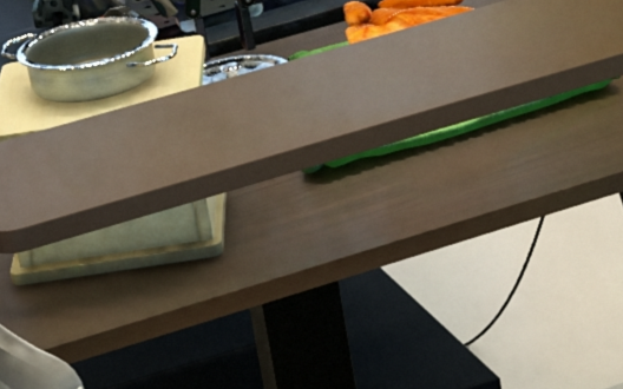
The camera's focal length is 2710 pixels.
The spot at (x=414, y=316) sits deeper in the scene than the silver pot located at (x=118, y=41), by 1.07 meters.
The spot at (x=143, y=383) sits deeper in the scene than the spot at (x=112, y=250), by 0.86 meters.
The spot at (x=566, y=143) sits deeper in the scene than the spot at (x=48, y=209), by 0.30 meters.
The spot at (x=472, y=307) sits deeper in the scene than the spot at (x=31, y=145), by 1.63 meters.
The real-world distance between the spot at (x=414, y=316) and the silver pot located at (x=118, y=41) is approximately 1.13 meters.
The spot at (x=31, y=145) lies at a distance from the spot at (x=566, y=143) of about 0.42 meters.
